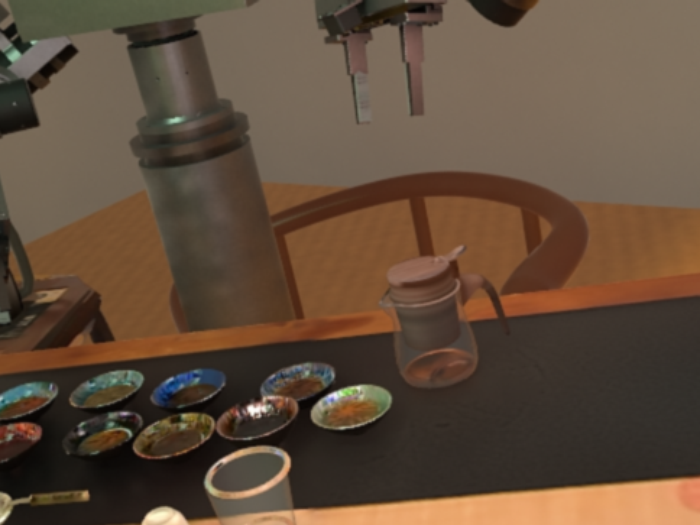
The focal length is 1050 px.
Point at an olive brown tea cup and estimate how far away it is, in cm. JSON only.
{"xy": [178, 449], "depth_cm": 108.4}
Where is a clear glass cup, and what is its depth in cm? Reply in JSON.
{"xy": [236, 488], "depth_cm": 94.7}
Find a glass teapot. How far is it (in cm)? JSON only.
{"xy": [444, 350], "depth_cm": 111.0}
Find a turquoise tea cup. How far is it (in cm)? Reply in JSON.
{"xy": [100, 392], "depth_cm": 123.8}
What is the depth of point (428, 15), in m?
0.869
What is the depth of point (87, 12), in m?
1.336
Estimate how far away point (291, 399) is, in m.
1.091
